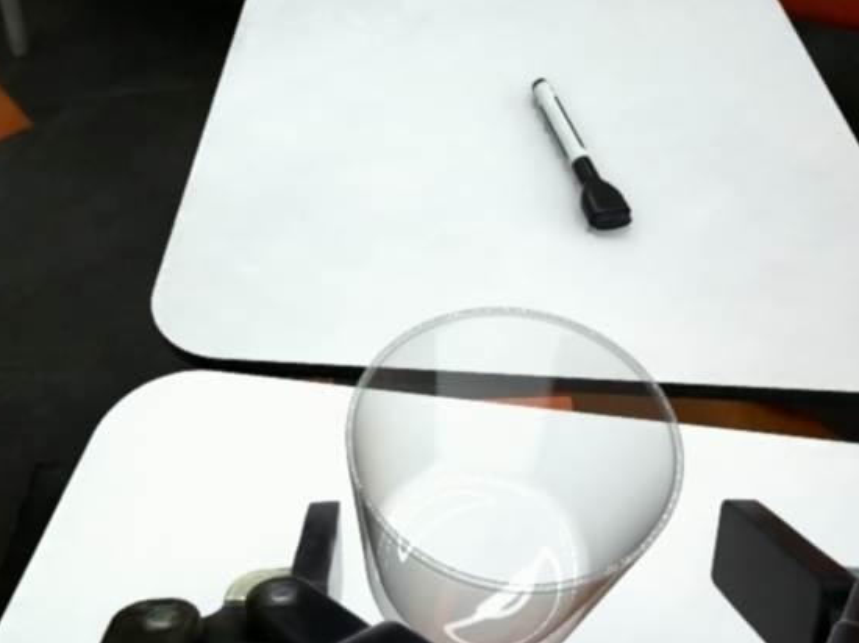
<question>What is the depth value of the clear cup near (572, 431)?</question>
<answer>21.1 centimeters</answer>
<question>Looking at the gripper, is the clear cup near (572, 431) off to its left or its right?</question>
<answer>Right</answer>
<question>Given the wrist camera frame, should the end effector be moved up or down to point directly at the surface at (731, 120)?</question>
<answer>Up</answer>
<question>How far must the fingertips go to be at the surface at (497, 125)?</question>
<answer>28.7 centimeters</answer>
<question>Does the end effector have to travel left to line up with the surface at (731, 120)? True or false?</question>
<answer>False</answer>
